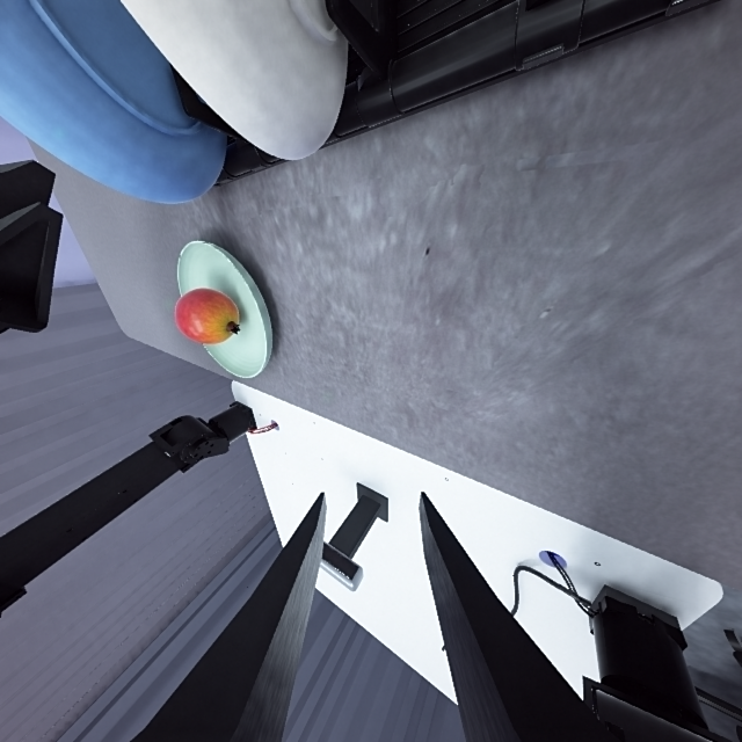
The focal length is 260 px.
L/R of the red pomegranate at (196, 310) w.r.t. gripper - left
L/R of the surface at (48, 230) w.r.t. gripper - left
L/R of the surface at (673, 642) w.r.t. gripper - right
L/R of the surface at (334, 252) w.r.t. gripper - left
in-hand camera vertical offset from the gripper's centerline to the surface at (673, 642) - down: 9 inches
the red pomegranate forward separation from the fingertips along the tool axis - 10 inches
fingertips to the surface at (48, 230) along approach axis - 5 inches
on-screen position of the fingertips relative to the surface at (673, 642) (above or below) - above
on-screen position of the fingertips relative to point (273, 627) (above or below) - above
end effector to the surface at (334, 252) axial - 9 inches
